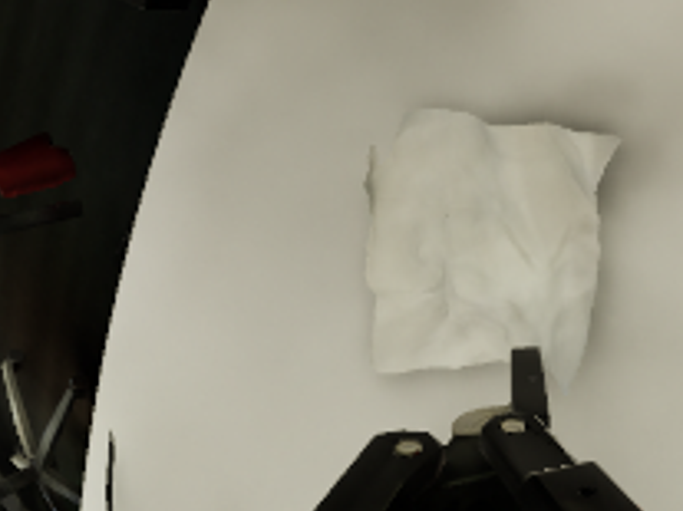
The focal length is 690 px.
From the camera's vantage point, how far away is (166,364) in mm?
422

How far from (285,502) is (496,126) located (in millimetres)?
253

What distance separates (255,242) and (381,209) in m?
0.082

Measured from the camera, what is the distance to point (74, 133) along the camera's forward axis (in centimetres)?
171.5

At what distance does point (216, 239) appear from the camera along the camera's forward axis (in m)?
0.372

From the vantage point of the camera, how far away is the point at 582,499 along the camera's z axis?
85 millimetres

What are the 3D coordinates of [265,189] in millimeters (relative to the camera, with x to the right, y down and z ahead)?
(-38, -33, 344)

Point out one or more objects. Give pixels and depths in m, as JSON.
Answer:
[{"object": "white crumpled tissue", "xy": [473, 298], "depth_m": 0.281}]

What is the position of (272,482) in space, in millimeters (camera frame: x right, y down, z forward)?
(-44, 131, 393)

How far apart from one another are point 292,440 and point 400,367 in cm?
10.0

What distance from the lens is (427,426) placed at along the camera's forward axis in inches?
12.58

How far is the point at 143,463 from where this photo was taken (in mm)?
468

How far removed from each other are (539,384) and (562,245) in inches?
5.19

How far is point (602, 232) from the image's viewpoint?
25.2cm

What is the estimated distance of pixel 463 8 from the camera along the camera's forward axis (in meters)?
0.267
